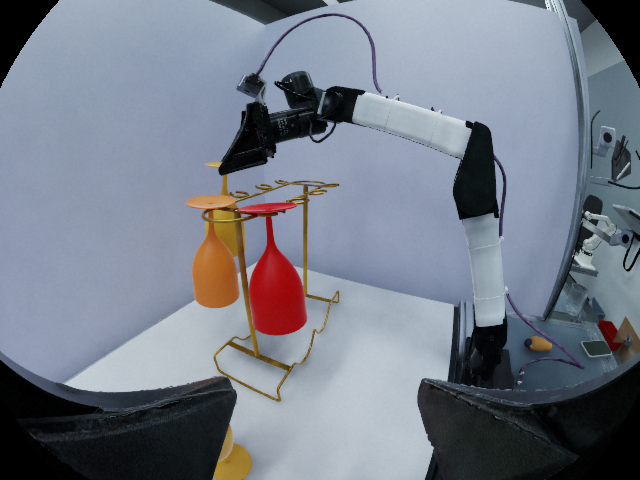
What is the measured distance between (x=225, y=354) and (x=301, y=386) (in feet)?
0.617

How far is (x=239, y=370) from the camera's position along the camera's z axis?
437 millimetres

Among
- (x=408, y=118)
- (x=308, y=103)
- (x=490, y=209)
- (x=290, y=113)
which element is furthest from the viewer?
(x=308, y=103)

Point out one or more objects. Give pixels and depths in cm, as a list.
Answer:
- clear container [571, 304]: 48.8 cm
- orange wine glass [217, 280]: 34.4 cm
- orange toy [534, 340]: 40.3 cm
- red wine glass [274, 317]: 29.9 cm
- gold wine glass rack [238, 220]: 27.7 cm

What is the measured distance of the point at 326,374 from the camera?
17.27 inches

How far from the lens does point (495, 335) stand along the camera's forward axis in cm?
32.2

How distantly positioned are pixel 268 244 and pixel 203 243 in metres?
0.118

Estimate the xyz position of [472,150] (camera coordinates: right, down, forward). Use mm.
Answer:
(199, -117, 261)

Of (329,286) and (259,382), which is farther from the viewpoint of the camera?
(329,286)

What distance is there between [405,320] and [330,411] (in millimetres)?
322

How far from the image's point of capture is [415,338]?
1.715ft

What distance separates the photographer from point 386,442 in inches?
11.44

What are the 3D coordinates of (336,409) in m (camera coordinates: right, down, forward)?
(0.029, 0.301, 0.361)

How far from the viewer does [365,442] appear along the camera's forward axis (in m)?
0.295

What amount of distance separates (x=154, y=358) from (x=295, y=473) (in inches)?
15.67

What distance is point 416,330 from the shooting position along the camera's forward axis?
1.800 feet

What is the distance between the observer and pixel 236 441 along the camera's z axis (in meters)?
0.287

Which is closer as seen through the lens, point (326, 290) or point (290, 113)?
point (290, 113)
